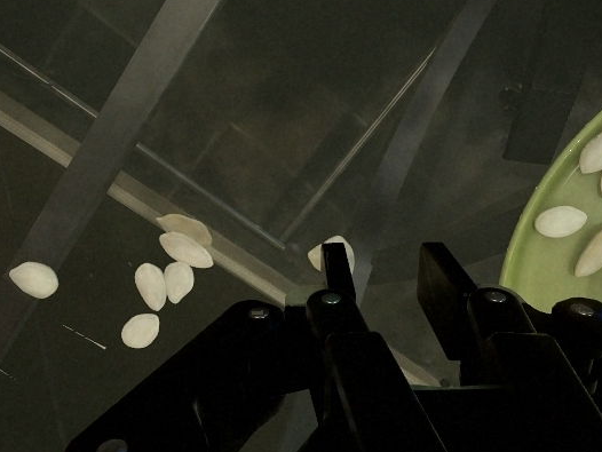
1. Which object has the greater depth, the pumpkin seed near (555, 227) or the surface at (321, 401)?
The pumpkin seed near (555, 227)
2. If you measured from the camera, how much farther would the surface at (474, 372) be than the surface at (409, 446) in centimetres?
About 5.6 cm
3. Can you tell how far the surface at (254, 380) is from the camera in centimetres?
About 12.0 cm
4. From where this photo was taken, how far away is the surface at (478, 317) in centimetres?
About 11.7 cm
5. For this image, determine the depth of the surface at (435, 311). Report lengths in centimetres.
About 15.3 cm
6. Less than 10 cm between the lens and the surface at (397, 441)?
Yes
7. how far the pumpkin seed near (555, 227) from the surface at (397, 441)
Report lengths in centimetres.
About 13.8 cm
